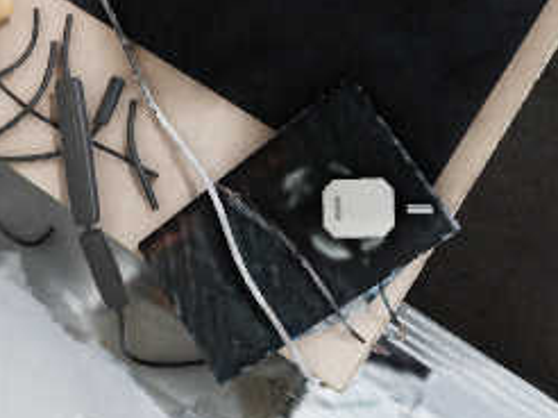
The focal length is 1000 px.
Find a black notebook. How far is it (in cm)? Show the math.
Pixel: (336, 139)
Edges: (283, 128), (395, 272)
Apparent size = √((395 − 283)² + (272 − 128)²) = 182 px
True size ≈ 14.1 cm
Depth = focal length × true size / apparent size = 1000 × 14.1 / 182 = 77.5 cm
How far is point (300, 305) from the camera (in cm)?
76.2
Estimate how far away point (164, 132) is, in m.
0.823
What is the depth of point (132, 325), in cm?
95.4
